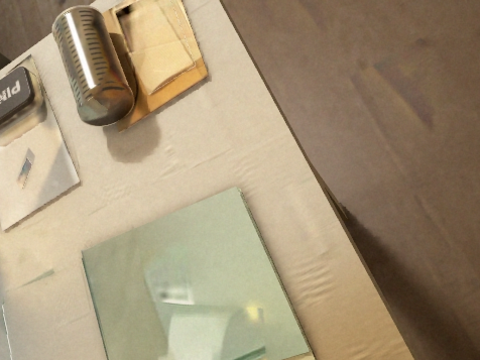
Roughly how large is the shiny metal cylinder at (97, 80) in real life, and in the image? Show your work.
Actual span ≈ 17.2 cm
Edge pixels: (73, 7), (112, 123)
Apparent span = √((112 - 73)² + (123 - 7)²) = 122 px
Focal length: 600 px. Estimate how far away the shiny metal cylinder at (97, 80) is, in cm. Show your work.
Distance from the camera = focal length × actual span / apparent span = 600 × 17.2 / 122 = 84.6 cm
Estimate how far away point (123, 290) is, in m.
0.72
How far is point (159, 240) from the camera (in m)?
0.72
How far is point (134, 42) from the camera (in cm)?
84.1
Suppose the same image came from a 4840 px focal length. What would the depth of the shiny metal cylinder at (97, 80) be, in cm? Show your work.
Distance from the camera = focal length × actual span / apparent span = 4840 × 17.2 / 122 = 682.4 cm
